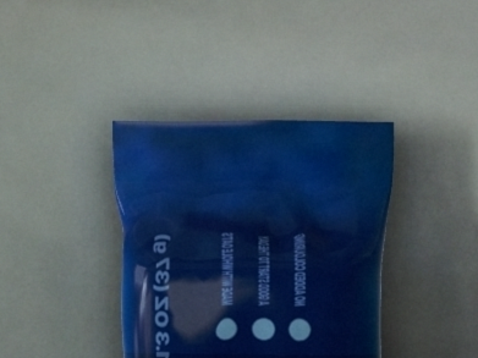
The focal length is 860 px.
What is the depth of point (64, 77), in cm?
16.5
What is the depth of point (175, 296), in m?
0.14
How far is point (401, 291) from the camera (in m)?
0.16
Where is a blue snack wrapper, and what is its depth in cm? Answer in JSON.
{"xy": [242, 246], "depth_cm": 13.9}
